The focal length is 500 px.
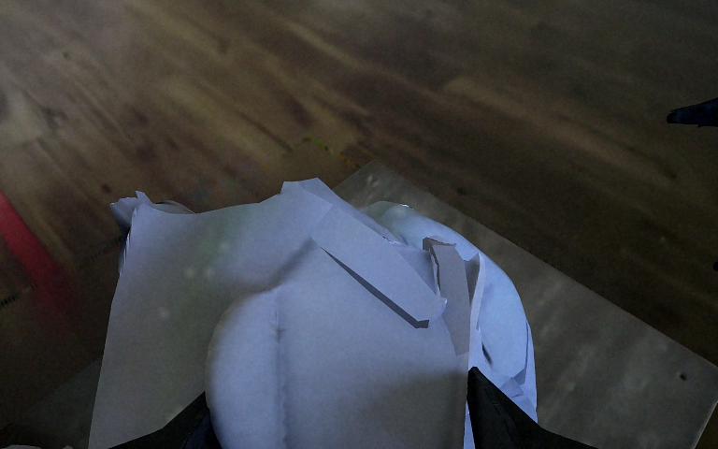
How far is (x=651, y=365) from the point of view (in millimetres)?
425

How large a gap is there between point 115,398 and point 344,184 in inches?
18.07

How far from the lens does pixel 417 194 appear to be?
564 millimetres

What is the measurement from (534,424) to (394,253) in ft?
0.152

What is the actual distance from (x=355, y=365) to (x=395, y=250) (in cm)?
2.7

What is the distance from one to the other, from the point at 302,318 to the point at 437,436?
3.5 cm

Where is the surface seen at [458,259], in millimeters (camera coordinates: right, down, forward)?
(21, 8, 108)

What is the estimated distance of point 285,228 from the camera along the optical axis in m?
0.122

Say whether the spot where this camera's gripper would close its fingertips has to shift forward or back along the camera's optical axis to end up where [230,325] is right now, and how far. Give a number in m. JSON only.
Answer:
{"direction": "back", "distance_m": 0.017}

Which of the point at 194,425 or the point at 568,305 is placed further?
the point at 568,305

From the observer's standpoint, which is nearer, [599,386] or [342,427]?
[342,427]

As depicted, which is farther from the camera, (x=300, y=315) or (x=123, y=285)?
(x=123, y=285)

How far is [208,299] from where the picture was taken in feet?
0.392

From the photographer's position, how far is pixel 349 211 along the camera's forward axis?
123 millimetres

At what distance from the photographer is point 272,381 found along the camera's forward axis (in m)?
0.093

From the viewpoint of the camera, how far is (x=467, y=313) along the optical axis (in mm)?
103

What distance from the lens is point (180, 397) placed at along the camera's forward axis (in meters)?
0.114

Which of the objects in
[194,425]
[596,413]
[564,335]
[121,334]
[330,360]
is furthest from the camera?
[564,335]

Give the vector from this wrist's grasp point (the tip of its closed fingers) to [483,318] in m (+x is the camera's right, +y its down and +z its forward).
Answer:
(0.048, 0.003, 0.079)

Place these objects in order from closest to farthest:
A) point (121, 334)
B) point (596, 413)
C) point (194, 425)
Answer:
point (194, 425) < point (121, 334) < point (596, 413)

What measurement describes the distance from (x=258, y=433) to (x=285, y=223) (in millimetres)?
52

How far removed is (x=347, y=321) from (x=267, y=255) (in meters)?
0.026

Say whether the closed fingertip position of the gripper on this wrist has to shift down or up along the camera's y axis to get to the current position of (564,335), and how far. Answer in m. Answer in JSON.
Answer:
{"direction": "down", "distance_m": 0.066}

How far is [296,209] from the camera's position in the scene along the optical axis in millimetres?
123

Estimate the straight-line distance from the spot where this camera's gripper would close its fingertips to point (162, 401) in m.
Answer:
0.047

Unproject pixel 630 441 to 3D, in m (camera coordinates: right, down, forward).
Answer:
(0.208, 0.166, 0.385)

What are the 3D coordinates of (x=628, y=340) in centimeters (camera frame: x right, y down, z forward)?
(23.6, 10.2, 44.1)
